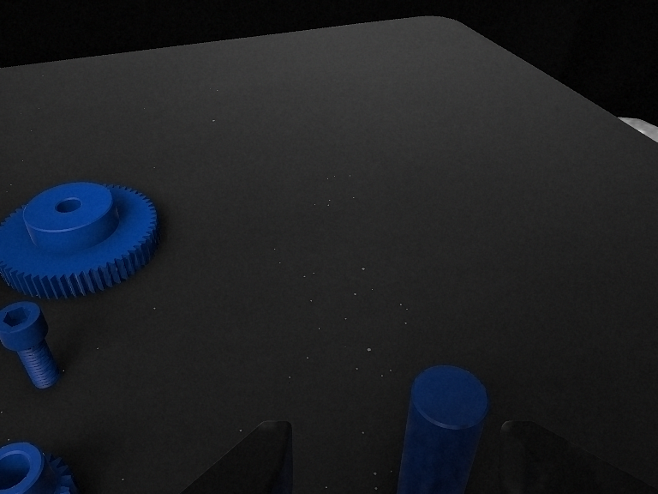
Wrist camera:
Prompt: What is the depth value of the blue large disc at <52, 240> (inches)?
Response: It's about 8.5 in away.

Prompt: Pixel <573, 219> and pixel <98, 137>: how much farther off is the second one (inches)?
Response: About 2.3 in.

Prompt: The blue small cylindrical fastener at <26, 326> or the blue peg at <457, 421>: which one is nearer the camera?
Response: The blue peg, it seems.

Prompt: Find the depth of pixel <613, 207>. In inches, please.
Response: Around 10.2 in.

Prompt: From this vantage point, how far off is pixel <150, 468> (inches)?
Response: Its depth is about 6.4 in.

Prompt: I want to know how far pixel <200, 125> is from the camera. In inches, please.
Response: Around 12.6 in.

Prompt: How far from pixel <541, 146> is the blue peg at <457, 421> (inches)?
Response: Somewhere around 8.7 in.

